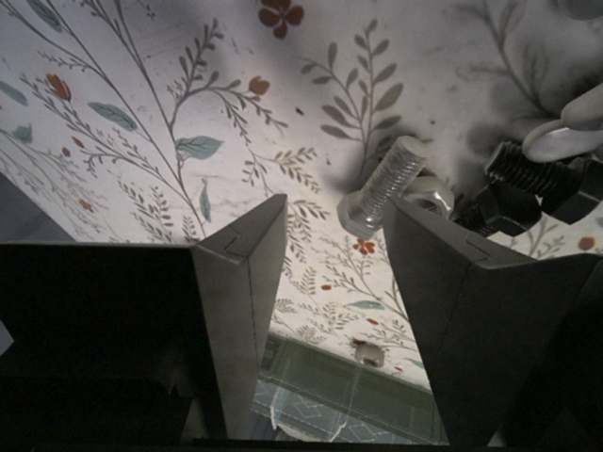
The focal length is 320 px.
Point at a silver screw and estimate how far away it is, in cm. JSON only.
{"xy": [364, 207], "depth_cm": 14.9}
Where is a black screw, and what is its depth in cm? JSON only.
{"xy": [568, 202], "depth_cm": 10.9}
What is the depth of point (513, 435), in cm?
5.8
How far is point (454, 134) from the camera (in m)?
0.13
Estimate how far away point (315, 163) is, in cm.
16.3
